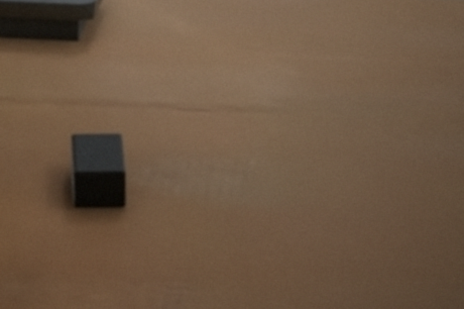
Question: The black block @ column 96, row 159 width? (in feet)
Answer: 0.1 feet

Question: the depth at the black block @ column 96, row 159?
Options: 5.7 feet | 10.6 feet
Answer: 5.7 feet

